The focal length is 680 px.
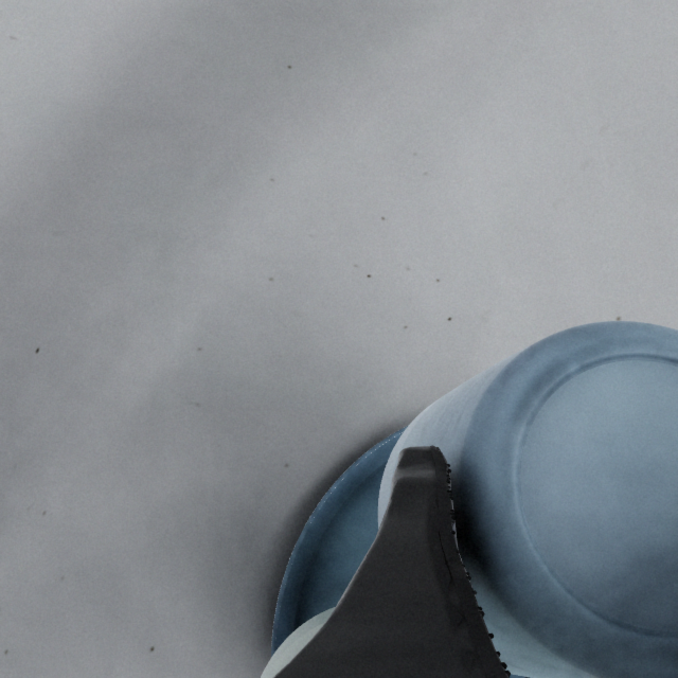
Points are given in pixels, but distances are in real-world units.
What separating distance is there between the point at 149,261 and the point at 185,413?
72 mm

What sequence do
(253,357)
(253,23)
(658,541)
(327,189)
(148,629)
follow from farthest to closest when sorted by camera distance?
(253,23), (327,189), (253,357), (148,629), (658,541)

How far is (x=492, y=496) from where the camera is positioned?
10.2cm

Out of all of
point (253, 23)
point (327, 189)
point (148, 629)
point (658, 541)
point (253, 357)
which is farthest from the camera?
point (253, 23)

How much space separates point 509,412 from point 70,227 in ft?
0.85

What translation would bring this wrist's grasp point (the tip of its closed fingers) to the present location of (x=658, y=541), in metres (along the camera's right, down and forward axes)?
(0.000, 0.005, -0.012)

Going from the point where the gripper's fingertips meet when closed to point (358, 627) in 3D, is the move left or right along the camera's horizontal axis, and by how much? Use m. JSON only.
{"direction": "left", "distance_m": 0.046}

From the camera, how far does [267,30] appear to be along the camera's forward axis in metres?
0.34

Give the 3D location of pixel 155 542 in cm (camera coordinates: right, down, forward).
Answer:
(-7.2, 8.0, 26.8)

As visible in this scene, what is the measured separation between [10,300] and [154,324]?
0.07 meters

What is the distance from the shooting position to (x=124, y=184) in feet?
1.03

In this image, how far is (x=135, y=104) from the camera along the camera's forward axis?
1.072ft

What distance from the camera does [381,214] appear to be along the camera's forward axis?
30.5 centimetres

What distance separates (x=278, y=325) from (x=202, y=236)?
2.16 inches

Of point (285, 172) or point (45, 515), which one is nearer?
point (45, 515)

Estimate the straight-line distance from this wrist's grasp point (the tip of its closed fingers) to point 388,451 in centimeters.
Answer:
15.9

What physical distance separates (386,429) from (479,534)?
0.17 m

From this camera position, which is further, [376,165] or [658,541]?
[376,165]

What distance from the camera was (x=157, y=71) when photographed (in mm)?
332

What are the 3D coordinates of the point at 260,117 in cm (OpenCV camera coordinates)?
(-3.7, -10.5, 32.2)

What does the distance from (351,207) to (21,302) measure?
151mm

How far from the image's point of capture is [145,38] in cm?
33.8

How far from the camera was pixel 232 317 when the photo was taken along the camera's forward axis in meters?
0.29

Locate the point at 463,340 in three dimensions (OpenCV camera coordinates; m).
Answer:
(0.052, 0.001, 0.287)

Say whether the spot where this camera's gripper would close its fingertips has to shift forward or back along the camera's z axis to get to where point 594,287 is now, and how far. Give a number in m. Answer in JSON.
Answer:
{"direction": "forward", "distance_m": 0.179}

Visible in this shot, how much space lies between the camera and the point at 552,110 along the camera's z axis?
318 mm

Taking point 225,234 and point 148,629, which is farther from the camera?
point 225,234
